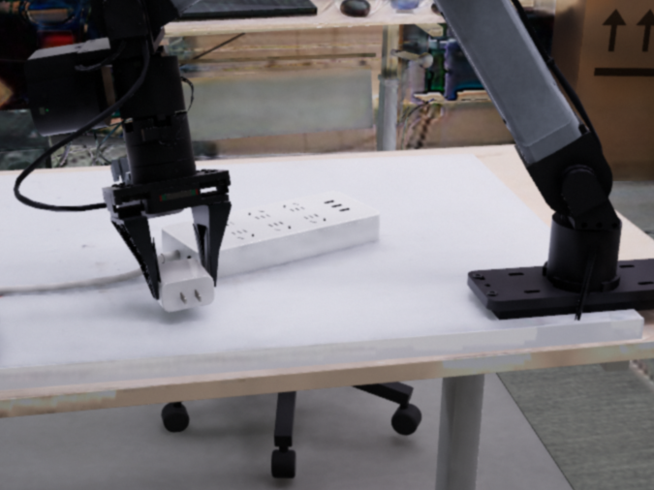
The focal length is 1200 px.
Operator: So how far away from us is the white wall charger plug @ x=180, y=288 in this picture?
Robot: Roughly 103.9cm
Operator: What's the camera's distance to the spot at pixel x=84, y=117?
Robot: Roughly 102.0cm
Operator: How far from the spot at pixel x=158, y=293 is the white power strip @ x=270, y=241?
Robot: Roughly 15.8cm
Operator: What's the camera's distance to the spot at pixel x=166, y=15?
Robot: Roughly 98.3cm
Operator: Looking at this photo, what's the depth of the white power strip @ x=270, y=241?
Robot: Roughly 116.3cm
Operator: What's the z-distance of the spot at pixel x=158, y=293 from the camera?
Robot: Roughly 104.3cm
